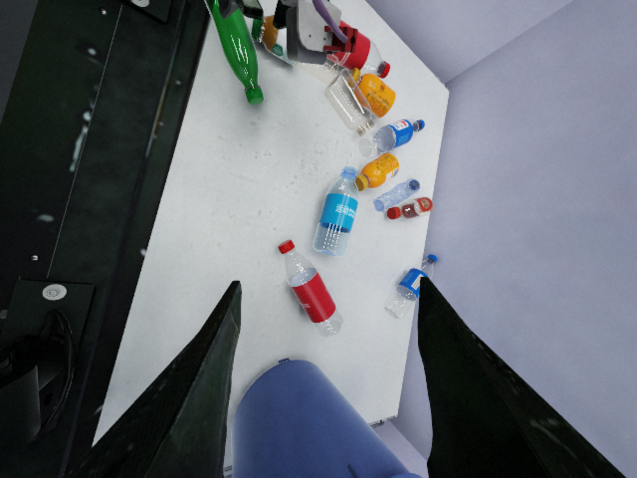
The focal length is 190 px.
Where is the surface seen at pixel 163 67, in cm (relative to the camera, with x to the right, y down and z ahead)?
(-24.9, -27.6, 31.2)

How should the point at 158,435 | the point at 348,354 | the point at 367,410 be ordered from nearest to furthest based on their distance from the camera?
the point at 158,435 < the point at 348,354 < the point at 367,410

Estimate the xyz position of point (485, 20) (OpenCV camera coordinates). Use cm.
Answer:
(45.1, -59.1, 52.5)

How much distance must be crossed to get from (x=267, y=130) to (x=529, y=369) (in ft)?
2.43

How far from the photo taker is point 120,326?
30.8 cm

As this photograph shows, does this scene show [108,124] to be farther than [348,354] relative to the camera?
No

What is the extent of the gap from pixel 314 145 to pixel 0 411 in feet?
1.72

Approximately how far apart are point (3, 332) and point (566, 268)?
91.0cm

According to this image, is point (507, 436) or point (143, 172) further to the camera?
point (143, 172)

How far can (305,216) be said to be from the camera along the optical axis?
440 mm

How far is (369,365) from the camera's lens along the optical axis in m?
0.55

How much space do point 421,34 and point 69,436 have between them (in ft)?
3.80

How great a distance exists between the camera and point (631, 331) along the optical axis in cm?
32.3

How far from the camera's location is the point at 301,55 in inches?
8.37

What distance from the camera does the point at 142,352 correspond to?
31.3 cm

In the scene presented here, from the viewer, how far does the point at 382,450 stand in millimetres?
252

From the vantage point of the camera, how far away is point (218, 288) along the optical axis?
0.36m

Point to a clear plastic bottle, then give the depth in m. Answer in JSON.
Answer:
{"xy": [408, 295], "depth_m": 0.533}

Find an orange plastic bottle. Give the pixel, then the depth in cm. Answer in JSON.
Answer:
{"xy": [388, 161], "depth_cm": 47.1}
